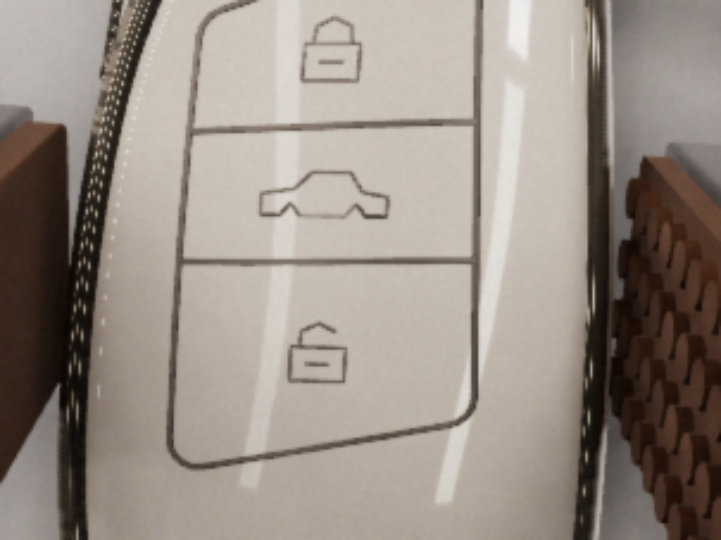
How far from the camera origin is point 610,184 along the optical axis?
9.4cm

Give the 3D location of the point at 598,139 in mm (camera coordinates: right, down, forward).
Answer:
(17, -9, 91)

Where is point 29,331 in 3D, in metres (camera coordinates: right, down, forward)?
(-0.023, 0.004, 0.089)

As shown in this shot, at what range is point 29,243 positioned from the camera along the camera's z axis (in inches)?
3.46

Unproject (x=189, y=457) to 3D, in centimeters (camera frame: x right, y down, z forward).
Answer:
(-1.2, 1.4, 9.3)

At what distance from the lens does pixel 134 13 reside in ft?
0.30

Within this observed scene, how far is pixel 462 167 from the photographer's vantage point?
9.0cm

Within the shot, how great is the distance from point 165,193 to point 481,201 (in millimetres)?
23

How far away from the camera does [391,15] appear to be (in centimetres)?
8.9

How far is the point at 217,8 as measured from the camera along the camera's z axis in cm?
9.0

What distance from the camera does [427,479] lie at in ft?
0.30

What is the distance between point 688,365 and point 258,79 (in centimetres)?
3.5

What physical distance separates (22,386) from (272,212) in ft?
0.07

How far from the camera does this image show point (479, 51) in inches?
3.51

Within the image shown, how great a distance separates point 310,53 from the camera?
90mm

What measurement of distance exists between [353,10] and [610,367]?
33 mm
